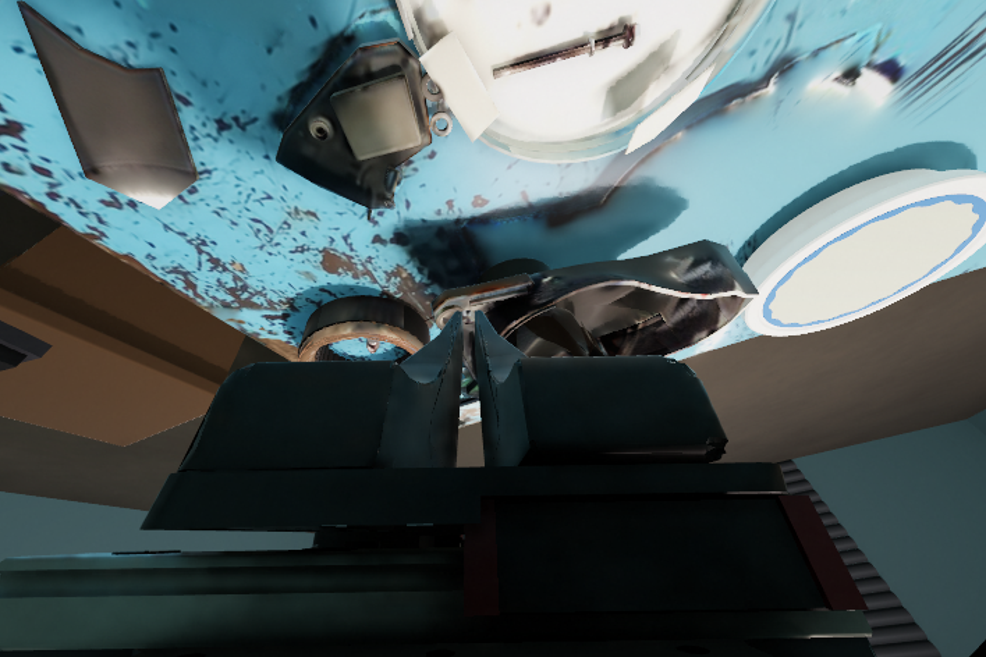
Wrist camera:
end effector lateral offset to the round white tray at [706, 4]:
0.113 m to the right.
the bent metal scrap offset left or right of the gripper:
0.152 m to the left.
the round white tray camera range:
0.148 m.
